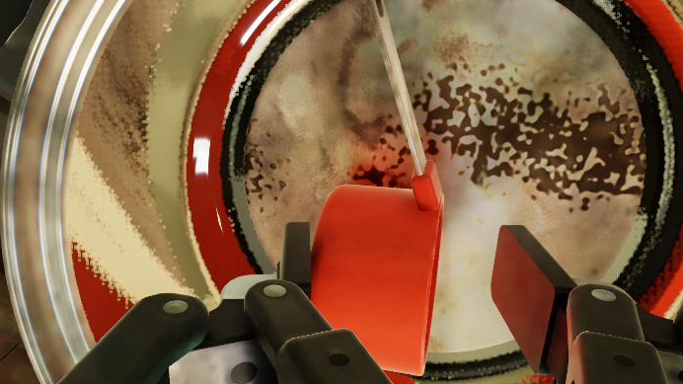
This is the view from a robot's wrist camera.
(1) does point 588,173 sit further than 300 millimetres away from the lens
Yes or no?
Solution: No.
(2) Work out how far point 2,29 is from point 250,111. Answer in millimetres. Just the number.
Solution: 139
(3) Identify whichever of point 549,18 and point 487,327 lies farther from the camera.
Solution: point 487,327
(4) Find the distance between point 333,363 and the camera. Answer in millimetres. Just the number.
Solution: 92
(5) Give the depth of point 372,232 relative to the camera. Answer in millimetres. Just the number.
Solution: 165
